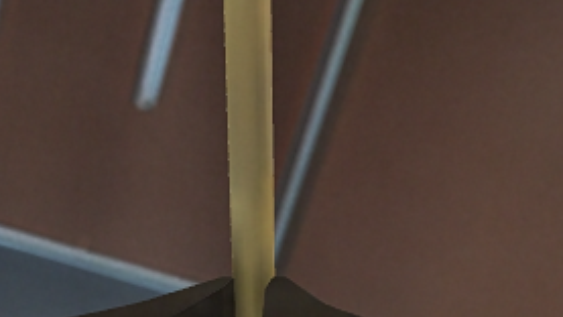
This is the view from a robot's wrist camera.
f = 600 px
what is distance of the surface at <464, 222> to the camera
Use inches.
Depth: 4.9 inches.
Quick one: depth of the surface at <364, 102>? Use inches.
Around 4.7 inches.
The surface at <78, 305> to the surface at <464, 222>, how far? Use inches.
Roughly 3.3 inches in a straight line.
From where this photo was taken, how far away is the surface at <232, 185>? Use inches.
3.7 inches from the camera.
